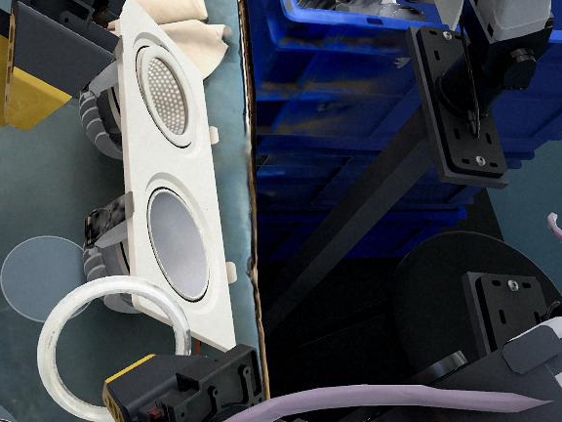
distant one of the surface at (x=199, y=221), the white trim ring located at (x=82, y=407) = the surface at (x=199, y=221)
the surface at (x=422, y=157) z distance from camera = 0.932 m
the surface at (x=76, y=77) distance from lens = 0.432 m
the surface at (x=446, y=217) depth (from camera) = 1.573 m
